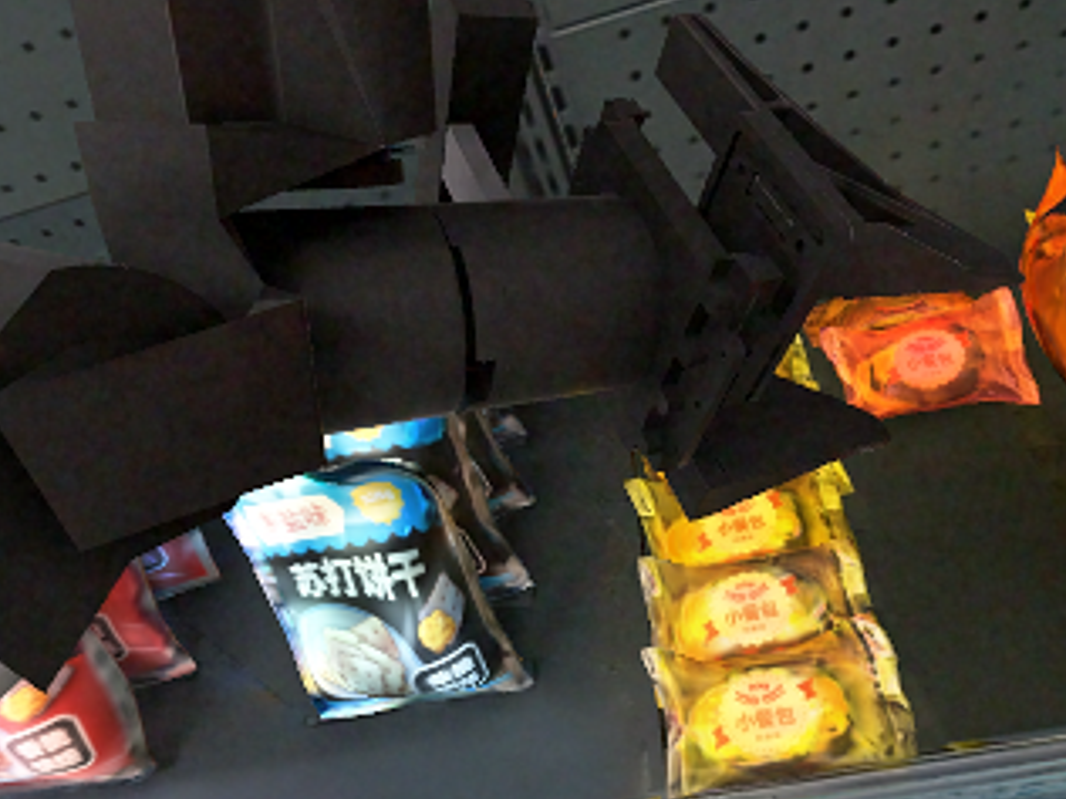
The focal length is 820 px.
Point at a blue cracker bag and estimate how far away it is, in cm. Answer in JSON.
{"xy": [362, 625], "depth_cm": 42.2}
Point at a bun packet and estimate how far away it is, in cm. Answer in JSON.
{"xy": [794, 716], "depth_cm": 37.8}
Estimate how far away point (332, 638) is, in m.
0.430
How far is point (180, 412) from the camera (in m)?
0.142
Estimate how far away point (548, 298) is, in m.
0.207
